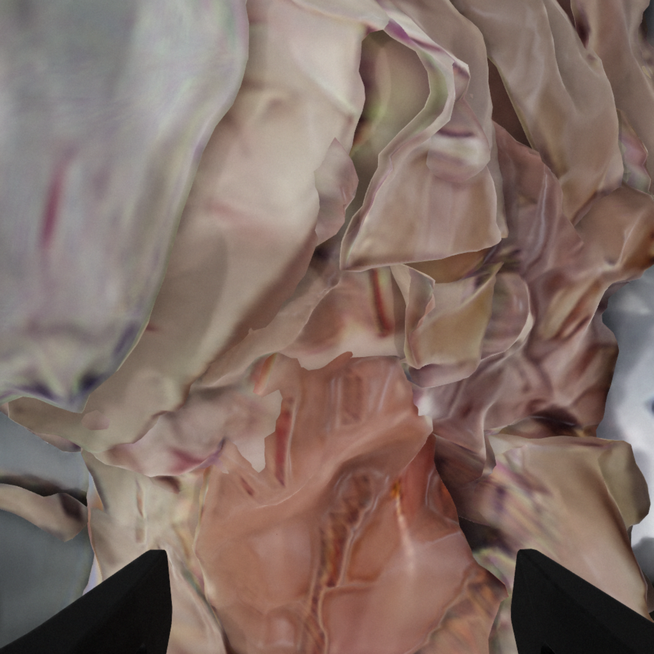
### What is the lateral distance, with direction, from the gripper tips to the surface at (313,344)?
left 0.6 centimeters

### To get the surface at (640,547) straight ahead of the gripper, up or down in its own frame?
down

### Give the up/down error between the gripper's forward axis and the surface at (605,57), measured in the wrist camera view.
up 8.9 centimeters

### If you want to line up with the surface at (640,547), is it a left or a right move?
right

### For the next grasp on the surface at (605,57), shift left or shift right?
right

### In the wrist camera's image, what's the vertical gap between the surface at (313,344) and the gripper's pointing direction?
up 0.8 centimeters

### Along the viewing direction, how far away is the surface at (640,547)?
about 26.0 centimeters

